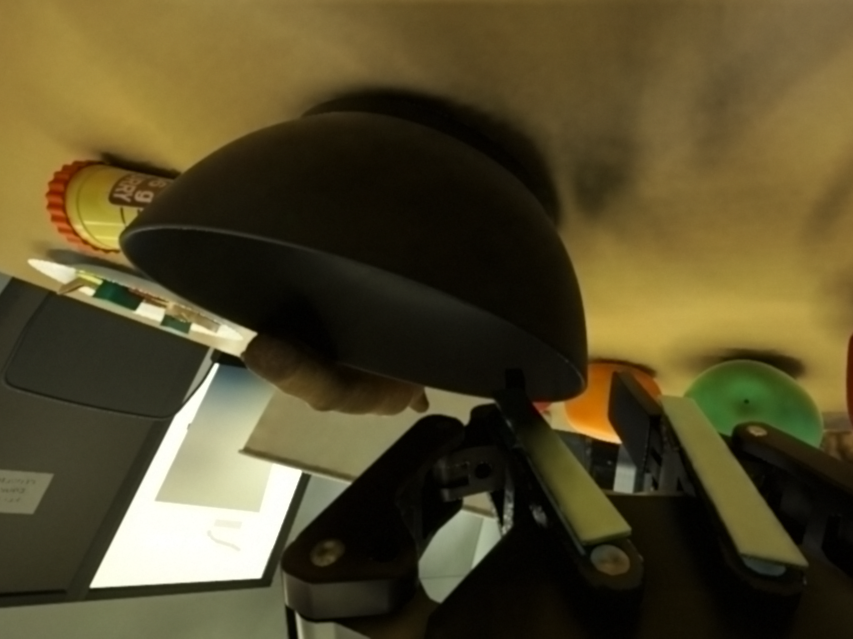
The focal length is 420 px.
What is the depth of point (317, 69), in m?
0.133
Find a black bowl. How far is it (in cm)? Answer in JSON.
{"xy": [274, 238], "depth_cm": 8.9}
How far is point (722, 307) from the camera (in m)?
0.210
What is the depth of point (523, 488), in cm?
9.1
